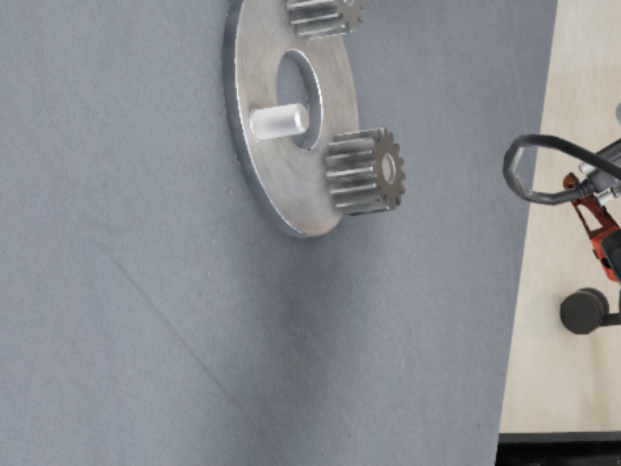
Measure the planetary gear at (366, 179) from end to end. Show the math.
Physical size ≈ 4.1 cm
Endpoints: (359, 131), (371, 213)
Size in the image = √((371 − 359)² + (213 − 131)²) = 83 px
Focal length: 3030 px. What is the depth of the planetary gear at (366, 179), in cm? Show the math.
Depth = focal length × physical size / size in the image = 3030 × 4.1 / 83 = 149.7 cm
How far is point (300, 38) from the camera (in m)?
1.521
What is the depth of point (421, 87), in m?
1.674
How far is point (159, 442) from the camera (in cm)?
136.0
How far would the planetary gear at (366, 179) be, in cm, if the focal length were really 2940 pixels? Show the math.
Depth = focal length × physical size / size in the image = 2940 × 4.1 / 83 = 145.2 cm
